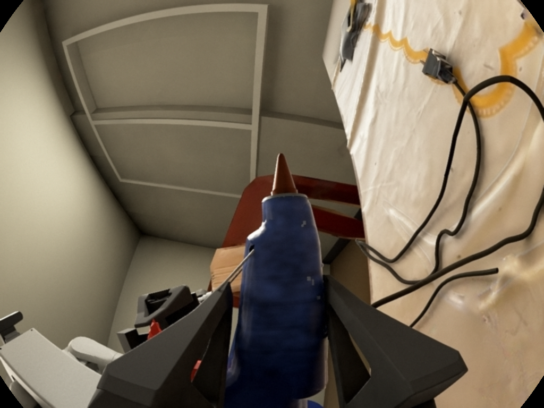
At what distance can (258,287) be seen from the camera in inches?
3.67

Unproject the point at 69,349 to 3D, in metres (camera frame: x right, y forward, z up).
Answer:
(-0.688, 0.405, -0.496)

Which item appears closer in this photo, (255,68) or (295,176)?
(295,176)

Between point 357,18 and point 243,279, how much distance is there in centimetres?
56.3

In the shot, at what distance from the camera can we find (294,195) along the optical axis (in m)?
0.105

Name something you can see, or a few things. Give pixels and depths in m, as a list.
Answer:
- black power cord (492, 249): 0.082 m
- blue hot glue gun (281, 259): 0.097 m

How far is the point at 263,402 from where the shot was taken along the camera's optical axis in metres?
0.079

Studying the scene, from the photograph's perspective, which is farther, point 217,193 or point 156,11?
point 217,193

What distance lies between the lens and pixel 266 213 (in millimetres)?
108

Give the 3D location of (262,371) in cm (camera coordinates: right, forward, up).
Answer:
(-0.4, 8.3, -7.8)

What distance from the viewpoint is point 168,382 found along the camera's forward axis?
0.121ft

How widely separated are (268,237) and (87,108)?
6.420 feet

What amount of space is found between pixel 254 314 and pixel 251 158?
4.895 ft

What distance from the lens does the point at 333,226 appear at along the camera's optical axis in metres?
0.600

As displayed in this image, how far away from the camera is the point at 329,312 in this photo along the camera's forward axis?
0.092 m

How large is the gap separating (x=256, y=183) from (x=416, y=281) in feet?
1.935

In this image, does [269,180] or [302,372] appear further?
[269,180]

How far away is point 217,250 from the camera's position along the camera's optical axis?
0.575 meters
